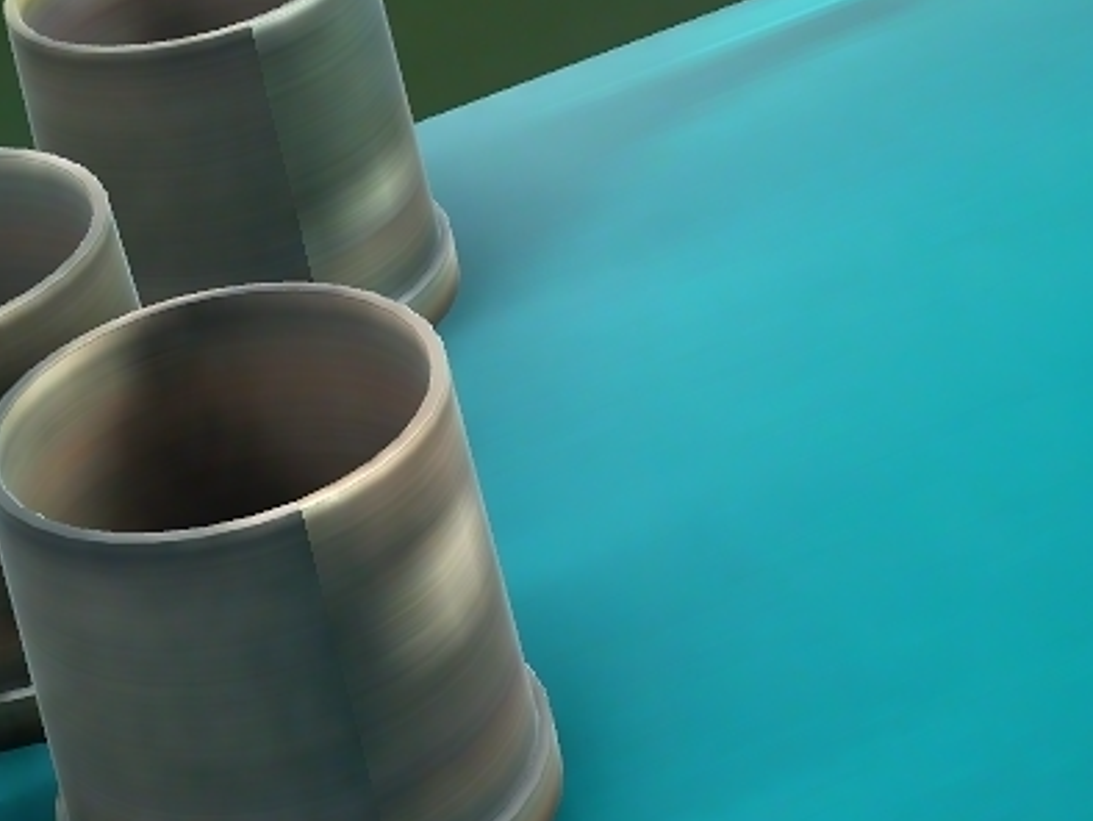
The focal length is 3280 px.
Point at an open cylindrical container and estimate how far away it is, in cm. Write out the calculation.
Pixel: (156, 464)
Opposite edges: (22, 640), (493, 536)
Size in pixels = sqrt((493 - 22)**2 + (640 - 536)**2) = 482 px
True size ~ 5.7 cm
Depth = focal length * true size / size in pixels = 3280 * 5.7 / 482 = 38.8 cm
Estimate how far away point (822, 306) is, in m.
0.502
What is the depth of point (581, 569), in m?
0.453
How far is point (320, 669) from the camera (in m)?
0.374
